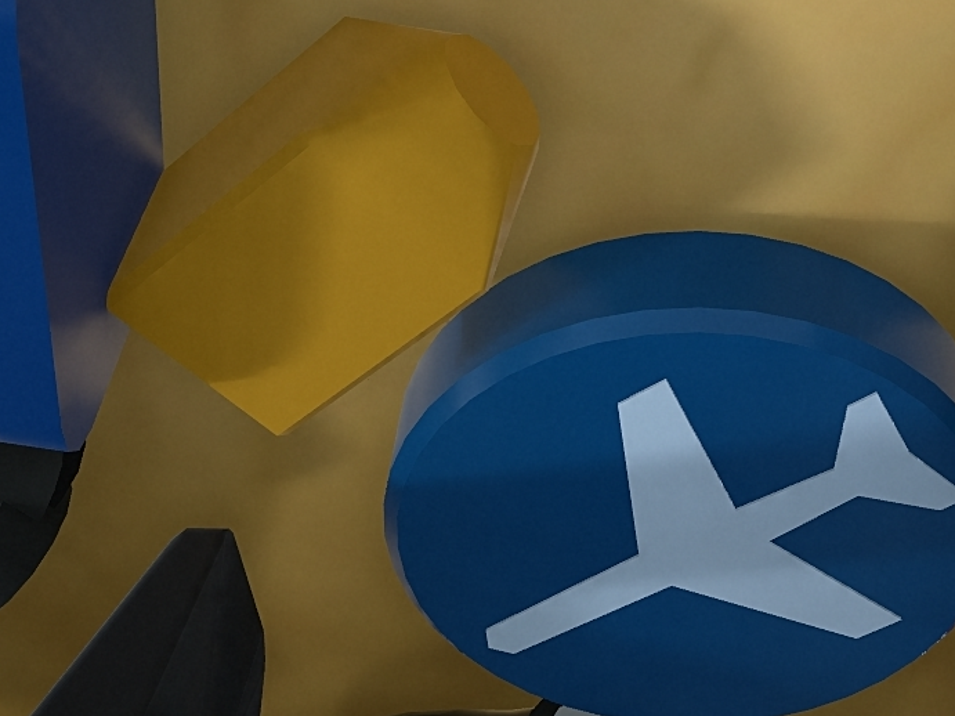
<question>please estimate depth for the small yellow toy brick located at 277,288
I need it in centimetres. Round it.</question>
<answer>9 cm</answer>
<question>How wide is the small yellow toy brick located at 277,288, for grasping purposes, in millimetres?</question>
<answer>24 mm</answer>
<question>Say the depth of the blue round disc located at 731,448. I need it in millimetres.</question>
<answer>100 mm</answer>
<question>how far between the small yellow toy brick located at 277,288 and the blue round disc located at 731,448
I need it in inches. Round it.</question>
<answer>1 in</answer>
